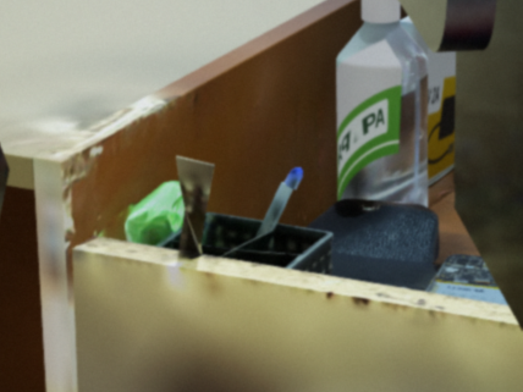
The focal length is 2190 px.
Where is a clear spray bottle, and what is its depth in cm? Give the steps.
Pixel: (365, 154)
Endpoints: (337, 113), (427, 113)
Apparent span = 427 - 337 = 90 px
Actual span: about 6.1 cm
Distance from the camera = focal length * actual span / apparent span = 2190 * 6.1 / 90 = 148.4 cm
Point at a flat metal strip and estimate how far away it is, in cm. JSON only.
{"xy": [196, 176], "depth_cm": 117.0}
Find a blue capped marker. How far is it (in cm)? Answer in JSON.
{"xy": [266, 224], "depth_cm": 126.5}
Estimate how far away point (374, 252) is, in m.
1.441
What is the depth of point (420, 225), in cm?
145.3
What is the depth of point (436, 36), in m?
0.666
